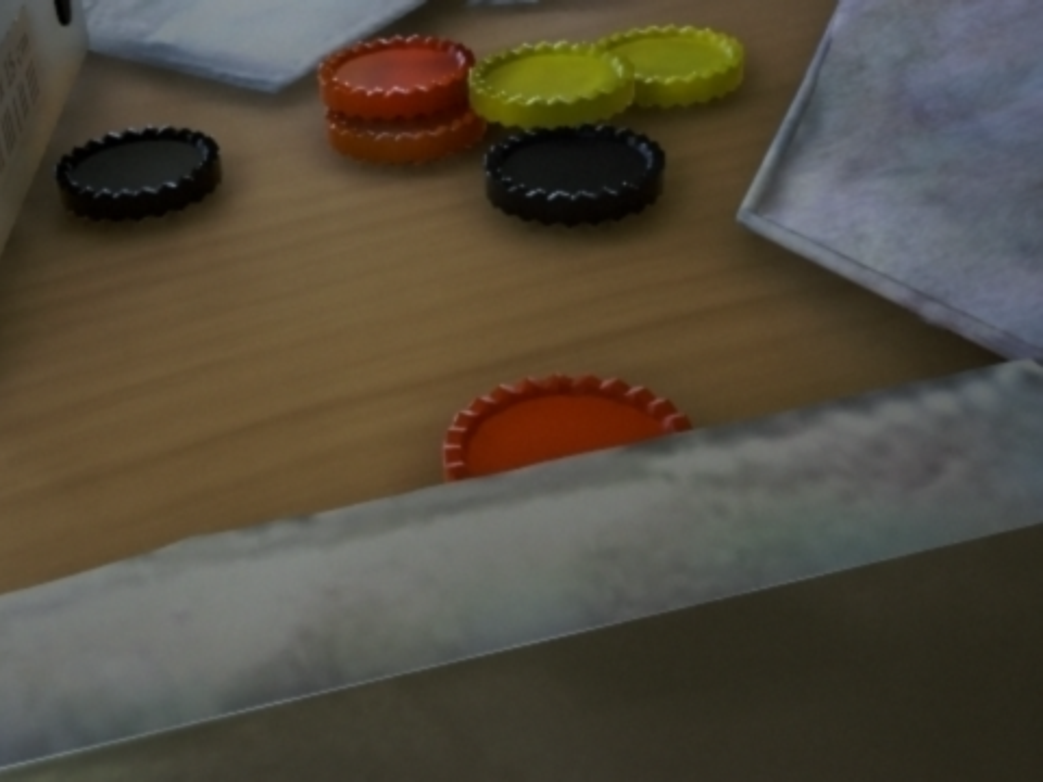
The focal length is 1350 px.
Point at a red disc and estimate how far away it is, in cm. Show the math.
Location: (437, 83)
Edges: (319, 87), (469, 70)
Size in the image = √((469 − 319)² + (87 − 70)²) = 151 px
Actual size ≈ 3.0 cm
Depth = focal length × actual size ÷ size in the image = 1350 × 3.0 ÷ 151 = 26.8 cm
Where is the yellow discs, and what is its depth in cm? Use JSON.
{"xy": [705, 66], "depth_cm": 27.6}
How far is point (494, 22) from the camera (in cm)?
32.4
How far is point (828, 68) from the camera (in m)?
0.264
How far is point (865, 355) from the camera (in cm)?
19.2
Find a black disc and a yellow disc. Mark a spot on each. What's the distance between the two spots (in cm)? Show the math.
Black disc: at (566, 161), depth ≈ 24.4 cm
Yellow disc: at (544, 98), depth ≈ 25.6 cm
Offset in the image plane ≈ 1.4 cm
Depth offset = 25.6 − 24.4 = 1.2 cm
Straight-line distance = √(offset in the image plane² + depth offset²) = √(1.4² + 1.2²) = 1.8 cm
